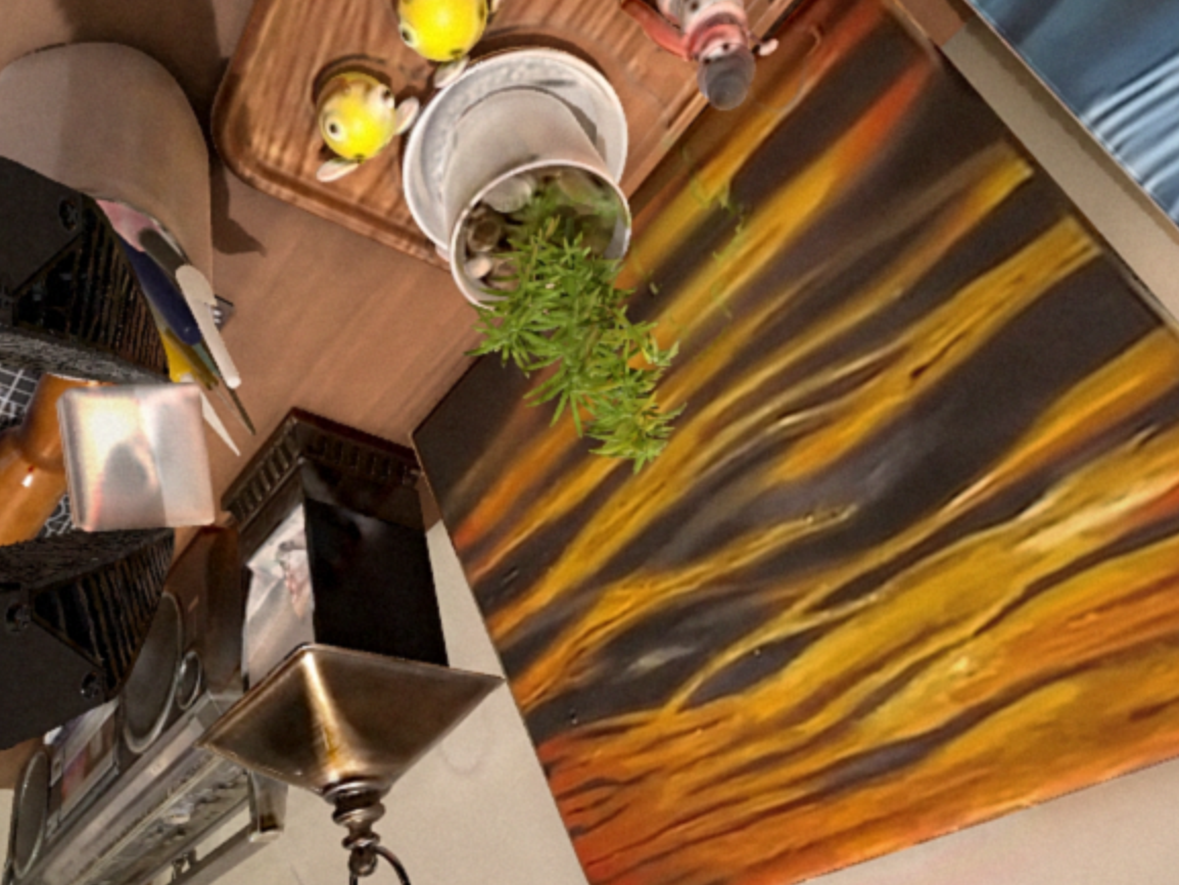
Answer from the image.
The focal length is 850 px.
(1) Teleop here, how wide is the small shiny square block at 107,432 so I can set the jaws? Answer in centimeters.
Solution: I'd put it at 3.0 cm.
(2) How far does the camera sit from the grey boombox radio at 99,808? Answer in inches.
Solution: It's roughly 24.0 in from the lens.
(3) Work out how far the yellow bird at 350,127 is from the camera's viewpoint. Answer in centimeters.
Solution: Depth: 31.6 cm.
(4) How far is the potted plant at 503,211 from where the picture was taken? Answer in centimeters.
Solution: About 32.1 cm from the camera.
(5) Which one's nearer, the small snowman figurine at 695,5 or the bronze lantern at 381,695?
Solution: That would be the small snowman figurine.
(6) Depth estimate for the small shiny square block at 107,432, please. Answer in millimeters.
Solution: Approximately 180 mm.
